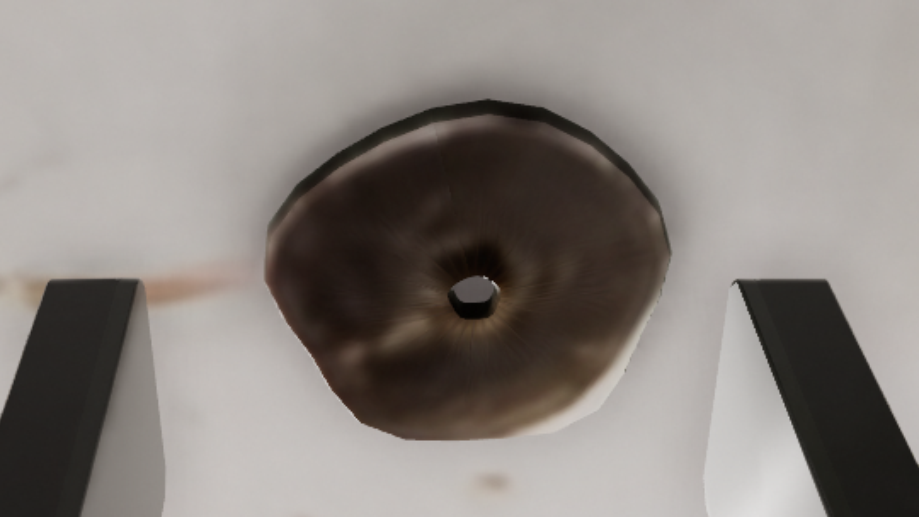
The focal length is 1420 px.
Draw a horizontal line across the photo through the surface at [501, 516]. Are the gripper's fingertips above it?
Yes
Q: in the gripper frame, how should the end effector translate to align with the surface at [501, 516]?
Right by 7 millimeters, down by 28 millimeters
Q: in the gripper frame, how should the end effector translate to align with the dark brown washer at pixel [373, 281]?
Left by 5 millimeters, up by 2 millimeters
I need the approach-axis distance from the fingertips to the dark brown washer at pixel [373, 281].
Approx. 9 millimeters
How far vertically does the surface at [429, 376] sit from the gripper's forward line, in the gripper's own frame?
Down by 8 millimeters
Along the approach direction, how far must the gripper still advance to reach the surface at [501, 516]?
Approx. 12 millimeters
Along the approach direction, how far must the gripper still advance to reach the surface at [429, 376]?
Approx. 9 millimeters
